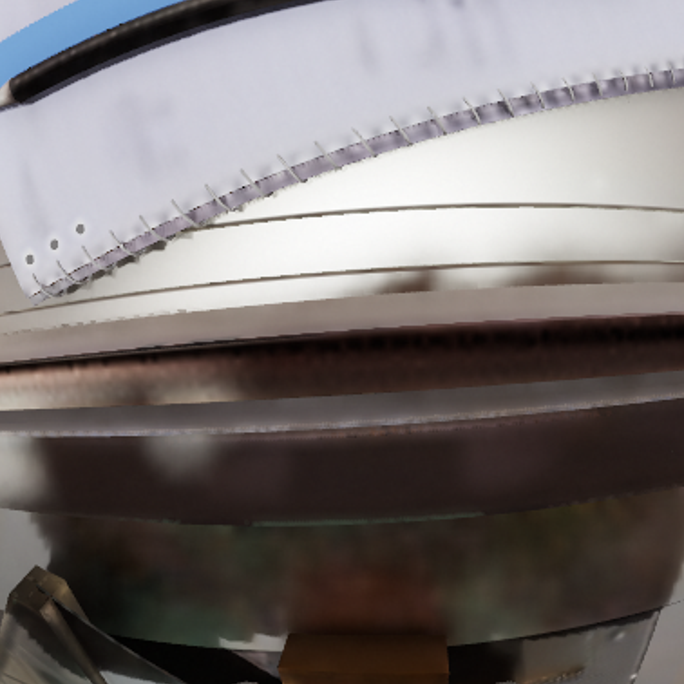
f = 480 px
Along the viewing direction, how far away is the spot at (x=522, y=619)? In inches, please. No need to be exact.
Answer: around 5in
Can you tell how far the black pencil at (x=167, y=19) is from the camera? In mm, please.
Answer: around 78mm
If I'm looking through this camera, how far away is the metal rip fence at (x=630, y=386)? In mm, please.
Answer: around 64mm
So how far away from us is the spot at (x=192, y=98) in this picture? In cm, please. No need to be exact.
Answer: around 9cm
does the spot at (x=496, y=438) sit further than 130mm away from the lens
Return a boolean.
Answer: false
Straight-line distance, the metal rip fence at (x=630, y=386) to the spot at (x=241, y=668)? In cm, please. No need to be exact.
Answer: around 15cm
